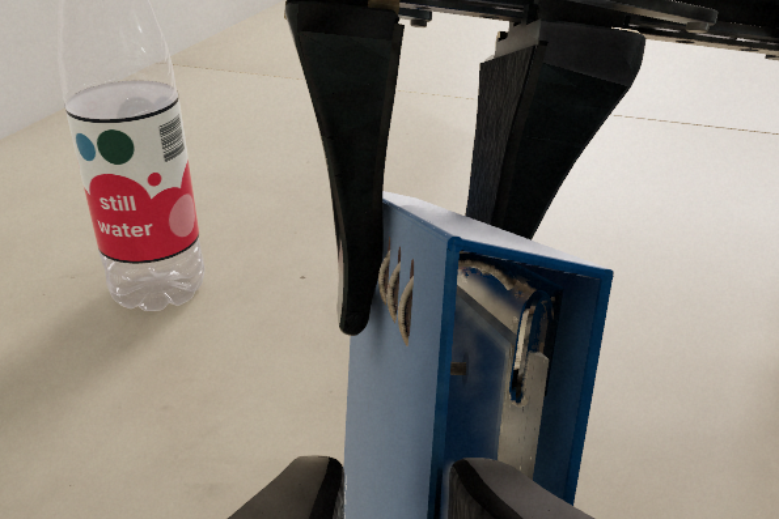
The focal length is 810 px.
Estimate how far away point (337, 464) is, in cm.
9.4
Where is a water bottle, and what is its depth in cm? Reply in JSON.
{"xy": [101, 67], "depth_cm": 41.8}
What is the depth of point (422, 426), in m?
0.11
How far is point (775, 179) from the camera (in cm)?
63.9
